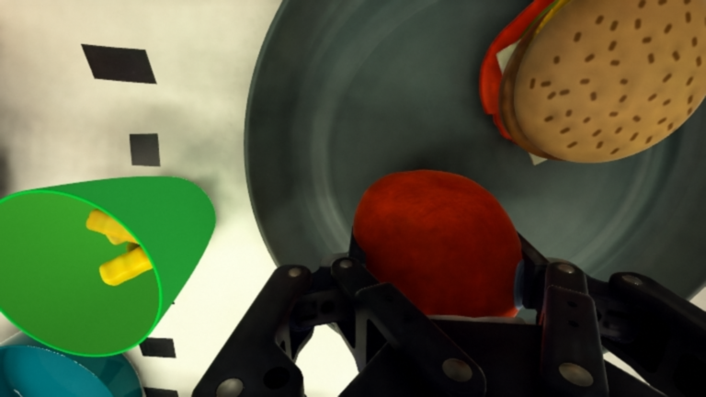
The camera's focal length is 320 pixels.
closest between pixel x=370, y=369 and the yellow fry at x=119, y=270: pixel x=370, y=369
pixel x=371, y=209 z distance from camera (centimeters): 13.4
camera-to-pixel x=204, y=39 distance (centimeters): 17.6
